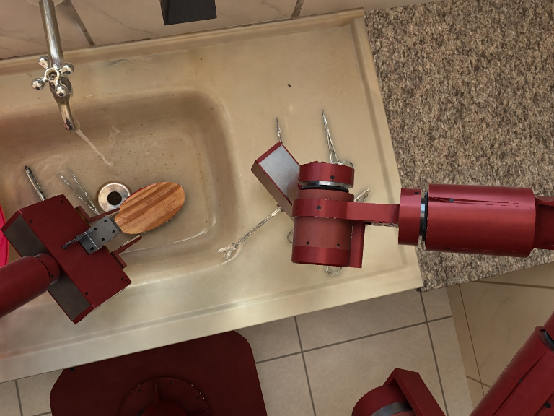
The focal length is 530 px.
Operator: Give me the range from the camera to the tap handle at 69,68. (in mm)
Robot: From the lens, the tap handle at 69,68 is about 624 millimeters away.
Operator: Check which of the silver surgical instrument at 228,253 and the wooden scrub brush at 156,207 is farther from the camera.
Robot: In this photo, of the silver surgical instrument at 228,253 and the wooden scrub brush at 156,207, the more distant one is the wooden scrub brush.
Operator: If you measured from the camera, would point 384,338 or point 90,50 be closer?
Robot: Between point 384,338 and point 90,50, the one that comes first in depth is point 90,50.
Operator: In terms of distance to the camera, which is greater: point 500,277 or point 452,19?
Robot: Given point 500,277 and point 452,19, the farther one from the lens is point 500,277.
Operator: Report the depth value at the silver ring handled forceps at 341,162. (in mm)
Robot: From the lens, the silver ring handled forceps at 341,162 is about 932 millimeters away.
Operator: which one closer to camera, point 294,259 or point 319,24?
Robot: From the camera's viewpoint, the closer of point 294,259 and point 319,24 is point 294,259.
